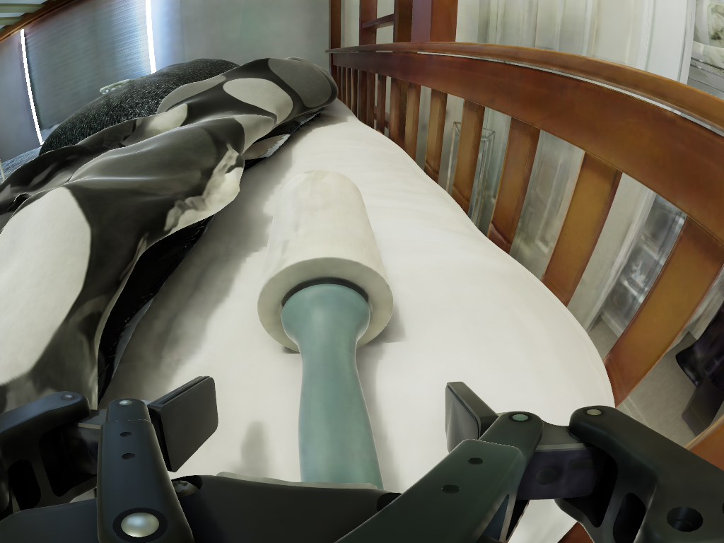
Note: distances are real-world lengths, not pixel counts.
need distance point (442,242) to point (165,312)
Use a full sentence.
Taking depth into account, point (442,242) and point (165,312) are 0.200 m apart.
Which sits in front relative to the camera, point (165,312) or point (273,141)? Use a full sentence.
In the comparison between point (165,312) and point (273,141), the closer to the camera is point (165,312).
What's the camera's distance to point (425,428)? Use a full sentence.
The distance from the camera to point (425,428) comes out to 0.138 m.
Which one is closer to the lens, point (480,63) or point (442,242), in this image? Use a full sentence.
Of the two, point (480,63) and point (442,242), the one nearest the camera is point (442,242).
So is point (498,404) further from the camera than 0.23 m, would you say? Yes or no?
No
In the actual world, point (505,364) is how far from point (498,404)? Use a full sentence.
In the real scene, point (505,364) and point (498,404) are separated by 0.024 m, point to point.
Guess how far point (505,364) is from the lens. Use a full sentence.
Relative to the camera, point (505,364) sits at a depth of 0.159 m.
